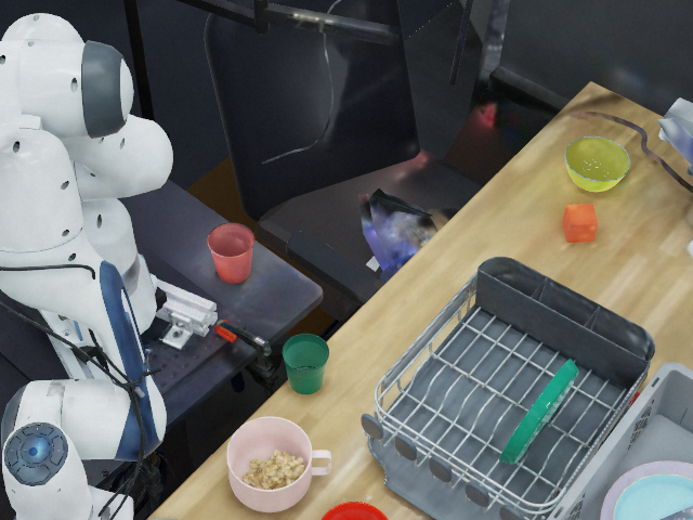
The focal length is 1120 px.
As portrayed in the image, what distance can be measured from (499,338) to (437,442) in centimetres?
23.0

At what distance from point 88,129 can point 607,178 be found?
1242mm

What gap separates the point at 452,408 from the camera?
5.833 feet

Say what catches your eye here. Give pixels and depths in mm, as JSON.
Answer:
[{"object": "pink bowl", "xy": [250, 438], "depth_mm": 1714}, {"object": "green plate", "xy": [530, 431], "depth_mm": 1580}, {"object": "dark green cup", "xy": [302, 352], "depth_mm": 1834}, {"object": "cutlery caddy", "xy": [507, 290], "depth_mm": 1791}, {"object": "red cup", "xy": [232, 246], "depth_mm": 1948}, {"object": "yellow bowl", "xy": [585, 154], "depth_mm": 2177}]

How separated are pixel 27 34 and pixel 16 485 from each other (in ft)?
1.648

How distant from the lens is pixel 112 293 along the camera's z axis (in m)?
1.228

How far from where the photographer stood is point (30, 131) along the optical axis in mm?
1158

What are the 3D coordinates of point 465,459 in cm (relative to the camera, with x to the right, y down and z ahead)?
(18.3, 30.8, 172.2)

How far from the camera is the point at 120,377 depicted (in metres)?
1.276

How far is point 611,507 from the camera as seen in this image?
1.693m

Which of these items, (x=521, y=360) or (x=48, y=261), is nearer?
(x=48, y=261)

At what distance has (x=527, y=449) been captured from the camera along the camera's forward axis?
1.684m

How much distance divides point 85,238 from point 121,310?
0.294ft

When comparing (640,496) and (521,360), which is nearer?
(640,496)

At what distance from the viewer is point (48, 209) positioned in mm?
1153

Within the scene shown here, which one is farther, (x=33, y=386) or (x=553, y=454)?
(x=553, y=454)

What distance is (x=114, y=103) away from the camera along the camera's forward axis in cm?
118.7

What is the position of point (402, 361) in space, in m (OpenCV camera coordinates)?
(0.086, 0.156, 1.728)
